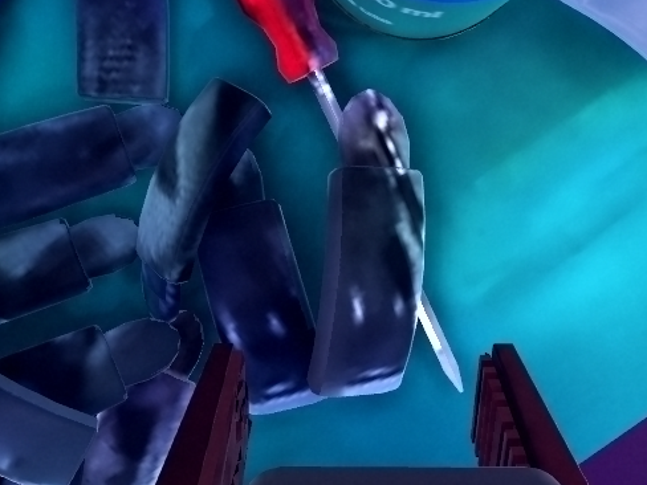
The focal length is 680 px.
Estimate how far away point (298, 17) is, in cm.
18.1
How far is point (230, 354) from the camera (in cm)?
12.8
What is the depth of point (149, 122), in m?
0.193
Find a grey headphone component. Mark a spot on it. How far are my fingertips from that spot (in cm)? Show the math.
Where the fingertips would meet: at (362, 392), depth ≈ 13.6 cm
Grey headphone component: at (377, 135), depth ≈ 18.8 cm
Forward = object depth - fingertip depth = 18.8 - 13.6 = 5.2 cm
Right of the fingertips ≈ 0.6 cm
Down from the fingertips ≈ -6.2 cm
Total distance = √(forward² + right² + down²) = √(5.2² + 0.6² + (-6.2)²) = 8.1 cm
